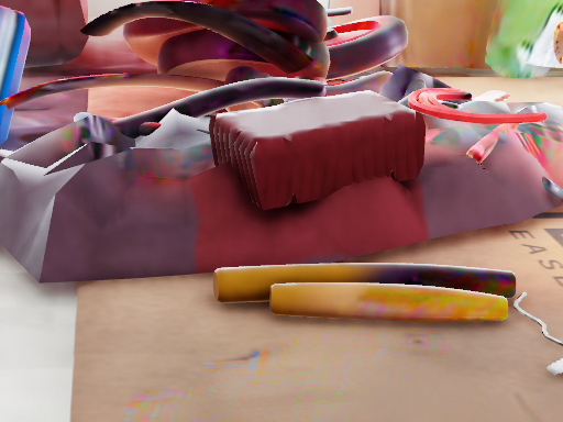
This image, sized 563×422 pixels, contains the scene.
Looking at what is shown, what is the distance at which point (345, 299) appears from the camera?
601mm

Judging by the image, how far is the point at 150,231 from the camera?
0.649 m

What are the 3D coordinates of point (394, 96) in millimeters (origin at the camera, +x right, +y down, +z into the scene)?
(73, -74, 836)

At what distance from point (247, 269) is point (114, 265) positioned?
0.072 meters

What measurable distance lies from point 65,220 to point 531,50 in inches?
23.14

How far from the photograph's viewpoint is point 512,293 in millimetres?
628

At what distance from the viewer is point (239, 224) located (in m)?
0.660

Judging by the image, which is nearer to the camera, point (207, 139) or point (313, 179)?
point (313, 179)

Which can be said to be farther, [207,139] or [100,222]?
[207,139]

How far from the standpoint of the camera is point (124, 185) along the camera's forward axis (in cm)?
66.7

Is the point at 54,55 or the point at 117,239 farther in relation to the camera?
the point at 54,55

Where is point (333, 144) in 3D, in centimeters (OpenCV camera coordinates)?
(2.7, -3.4, 66.0)

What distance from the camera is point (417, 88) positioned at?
82.4 cm

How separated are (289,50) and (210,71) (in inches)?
2.91

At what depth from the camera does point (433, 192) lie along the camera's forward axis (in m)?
0.706

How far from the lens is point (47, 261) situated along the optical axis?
63.5 cm

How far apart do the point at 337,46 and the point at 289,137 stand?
1.325 feet
